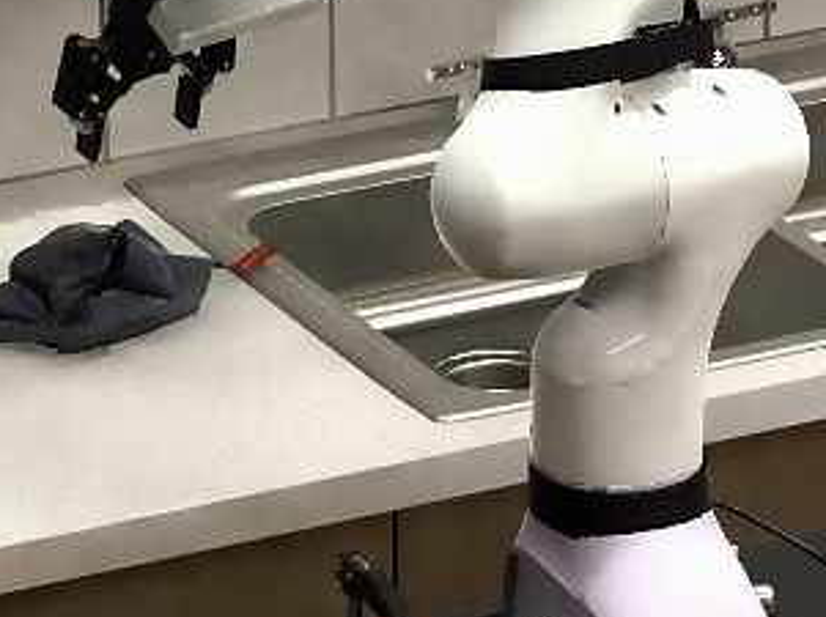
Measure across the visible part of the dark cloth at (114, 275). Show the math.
Physical span ~ 9.3 cm
Edge pixels: (102, 225), (131, 339)
Span in the image = sqrt((131 - 102)**2 + (339 - 225)**2) = 118 px
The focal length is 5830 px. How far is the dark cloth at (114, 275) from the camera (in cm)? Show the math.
Depth = focal length * physical span / span in the image = 5830 * 9.3 / 118 = 459.5 cm
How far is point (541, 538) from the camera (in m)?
3.745
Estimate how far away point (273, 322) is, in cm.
436.2
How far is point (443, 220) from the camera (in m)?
3.629
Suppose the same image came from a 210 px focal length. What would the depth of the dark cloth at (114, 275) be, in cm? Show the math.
Depth = focal length * physical span / span in the image = 210 * 9.3 / 118 = 16.6 cm
